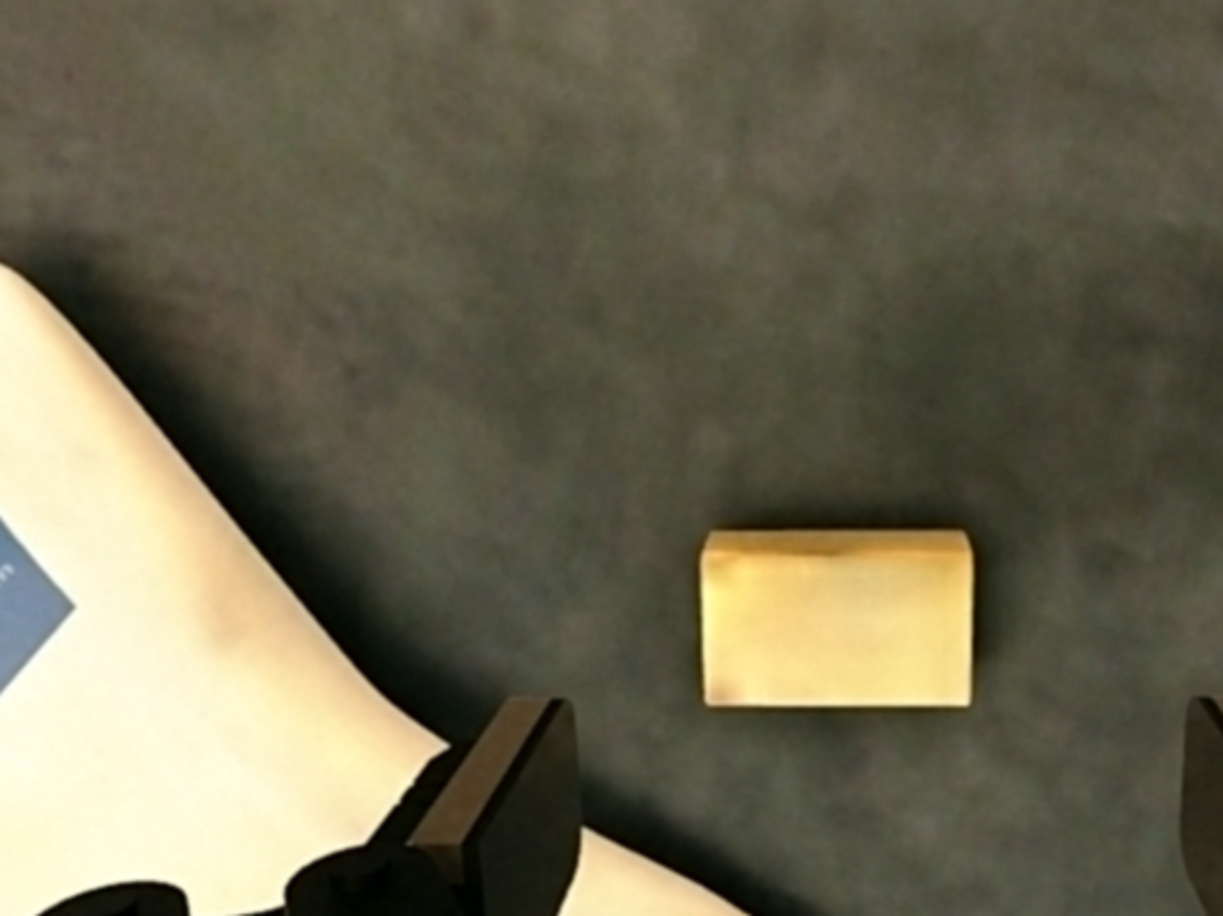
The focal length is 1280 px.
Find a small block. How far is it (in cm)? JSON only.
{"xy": [834, 610], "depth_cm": 19.3}
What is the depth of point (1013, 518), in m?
0.206
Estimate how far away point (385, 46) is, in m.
0.192
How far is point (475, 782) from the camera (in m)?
0.125
